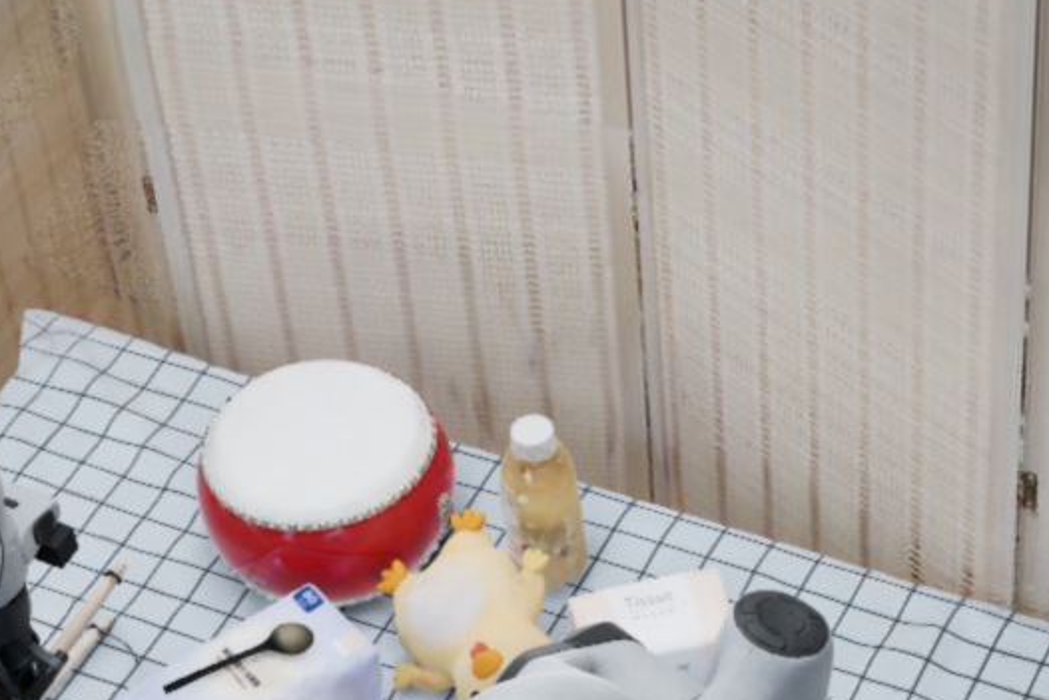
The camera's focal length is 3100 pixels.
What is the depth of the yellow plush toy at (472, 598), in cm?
274.9
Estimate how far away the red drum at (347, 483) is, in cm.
282.5
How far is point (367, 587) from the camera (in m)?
2.830
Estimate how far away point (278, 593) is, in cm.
283.6
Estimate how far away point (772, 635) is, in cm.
212.3
